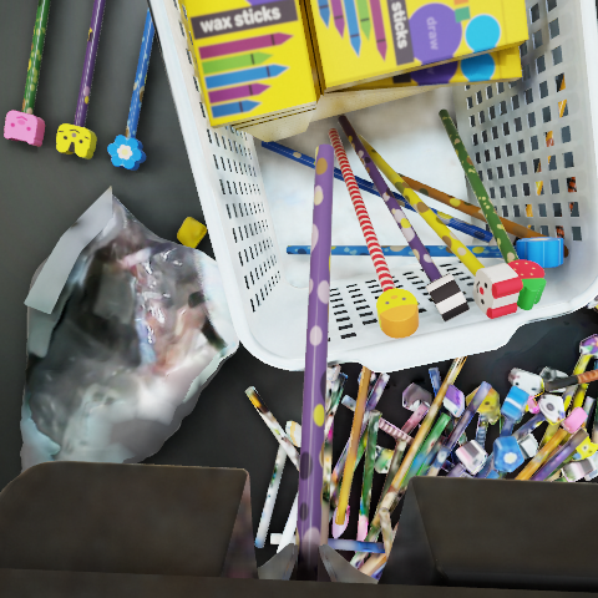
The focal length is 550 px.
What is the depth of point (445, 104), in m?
0.402
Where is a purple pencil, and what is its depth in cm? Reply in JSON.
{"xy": [322, 185], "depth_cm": 19.3}
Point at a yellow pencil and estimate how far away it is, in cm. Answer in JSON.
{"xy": [498, 297], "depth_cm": 25.7}
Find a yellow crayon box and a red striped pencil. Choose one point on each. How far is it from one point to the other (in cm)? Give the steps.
Yellow crayon box: pixel (272, 49), depth ≈ 25.0 cm
Red striped pencil: pixel (405, 322), depth ≈ 25.8 cm
Offset in the image plane ≈ 14.0 cm
Depth offset = 25.8 − 25.0 = 0.8 cm
Straight-line distance = √(offset in the image plane² + depth offset²) = √(14.0² + 0.8²) = 14.0 cm
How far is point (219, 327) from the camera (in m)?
0.374
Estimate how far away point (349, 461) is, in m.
0.418
